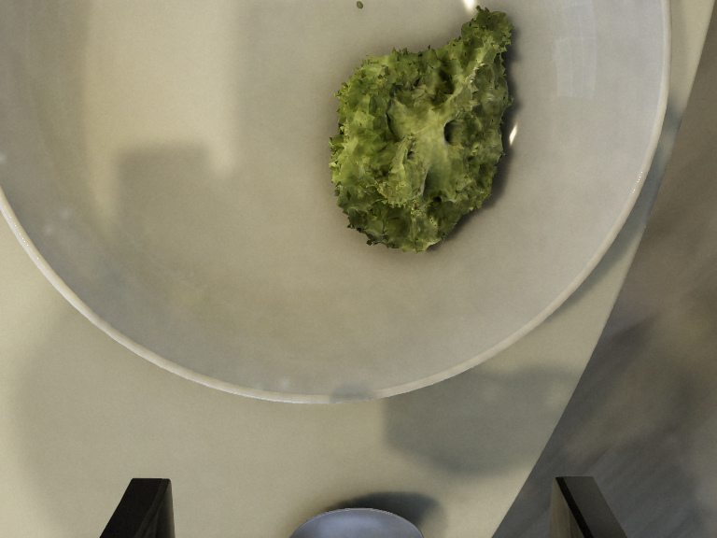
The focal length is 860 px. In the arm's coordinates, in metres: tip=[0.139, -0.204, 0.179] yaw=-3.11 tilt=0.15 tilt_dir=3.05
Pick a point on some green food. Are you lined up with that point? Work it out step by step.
Green food: pixel (421, 162)
Going straight down, the gripper lands at: (313, 332)
Offset right in the picture ≈ 0.030 m
Offset up in the picture ≈ 0.053 m
Picture right, in the arm's axes = (cos(yaw), sin(yaw)) = (cos(-3.11), sin(-3.11)) = (-1.000, -0.032)
Picture up, in the arm's axes = (-sin(yaw), cos(yaw)) = (0.032, -1.000)
Move = offset right * picture right + offset up * picture up = 0.030 * (-1.000, -0.032) + 0.053 * (0.032, -1.000) = (-0.028, -0.054) m
New position = tip + move = (0.139, -0.204) + (-0.028, -0.054) = (0.111, -0.258) m
Length of the move = sqrt((-0.028)^2 + (-0.054)^2) = 0.061 m
Lined up (within 0.02 m)? 0.061 >= 0.02, so no
